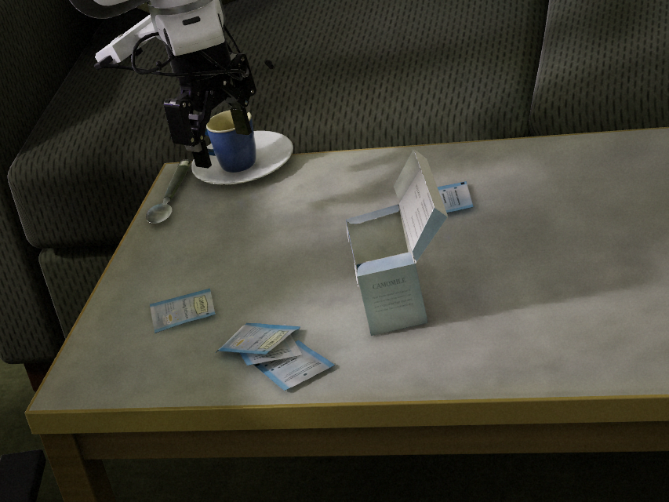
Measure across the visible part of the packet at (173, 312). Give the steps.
Actual span ≈ 7.5 cm
Opposite edges: (152, 318), (212, 302)
Apparent span = √((212 - 152)² + (318 - 302)²) = 62 px
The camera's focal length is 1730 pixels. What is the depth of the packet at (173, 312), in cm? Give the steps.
Depth = focal length × actual span / apparent span = 1730 × 7.5 / 62 = 209.3 cm
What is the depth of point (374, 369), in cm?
189.0
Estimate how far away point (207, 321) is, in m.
2.045
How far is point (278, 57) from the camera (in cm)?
260.7
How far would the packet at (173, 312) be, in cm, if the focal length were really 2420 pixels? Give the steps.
Depth = focal length × actual span / apparent span = 2420 × 7.5 / 62 = 292.7 cm
